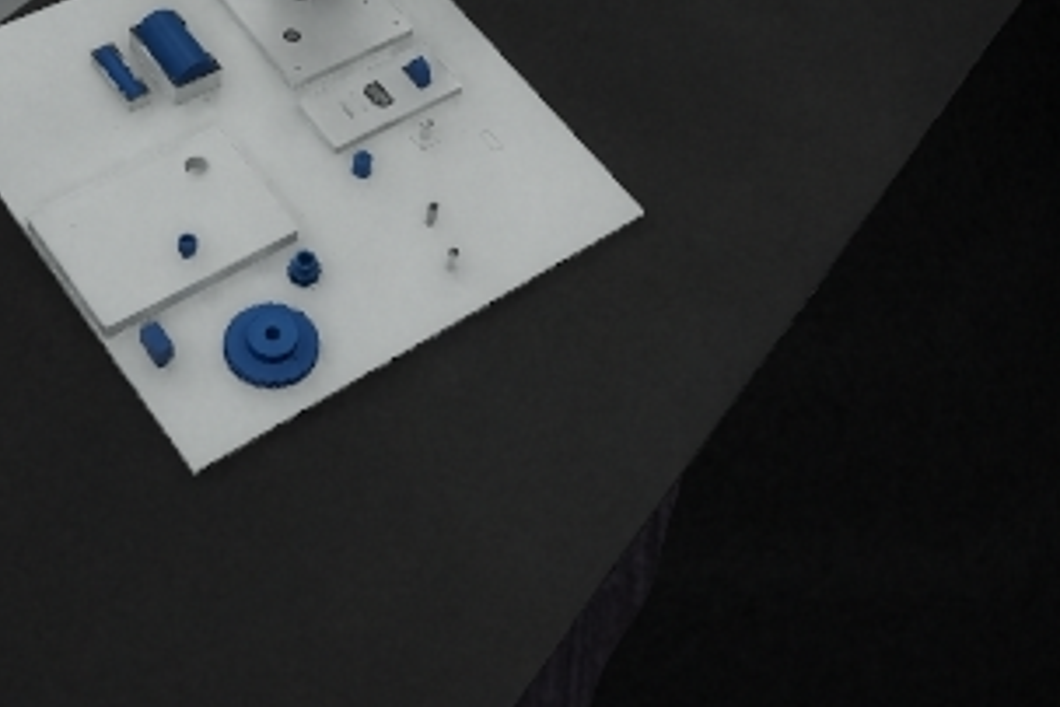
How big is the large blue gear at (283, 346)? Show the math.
Real size ≈ 6.1 cm
Edge pixels: (223, 346), (318, 346)
Size in pixels = 318 - 223 = 95 px
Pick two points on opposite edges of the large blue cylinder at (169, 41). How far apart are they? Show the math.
Real size ≈ 6.1 cm
Edge pixels: (147, 14), (197, 76)
Size in pixels = sqrt((197 - 147)^2 + (76 - 14)^2) = 80 px
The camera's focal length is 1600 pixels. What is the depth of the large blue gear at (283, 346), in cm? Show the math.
Distance from the camera = focal length * real size / size in pixels = 1600 * 6.1 / 95 = 102.7 cm
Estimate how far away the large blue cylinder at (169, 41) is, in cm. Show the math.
Distance from the camera = focal length * real size / size in pixels = 1600 * 6.1 / 80 = 122.0 cm
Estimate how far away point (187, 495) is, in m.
1.002
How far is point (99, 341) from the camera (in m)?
1.054
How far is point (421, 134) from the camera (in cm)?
118.2
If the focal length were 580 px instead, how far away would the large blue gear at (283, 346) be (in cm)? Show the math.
Distance from the camera = focal length * real size / size in pixels = 580 * 6.1 / 95 = 37.2 cm
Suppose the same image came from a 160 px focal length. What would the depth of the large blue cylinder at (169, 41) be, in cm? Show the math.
Distance from the camera = focal length * real size / size in pixels = 160 * 6.1 / 80 = 12.2 cm
